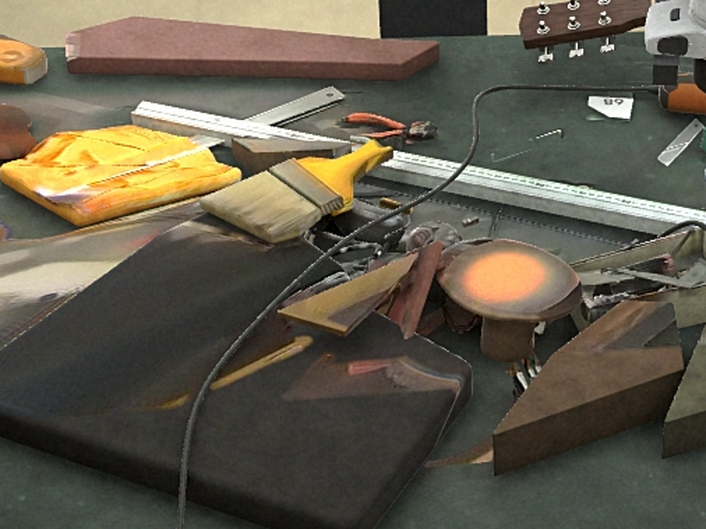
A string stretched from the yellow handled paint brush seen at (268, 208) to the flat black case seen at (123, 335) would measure 0.23 metres.
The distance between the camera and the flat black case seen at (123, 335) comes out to 2.60 metres.
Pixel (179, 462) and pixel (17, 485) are 0.18 metres apart.
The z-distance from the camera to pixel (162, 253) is 2.70 metres.
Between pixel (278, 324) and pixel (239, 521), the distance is 0.24 metres.
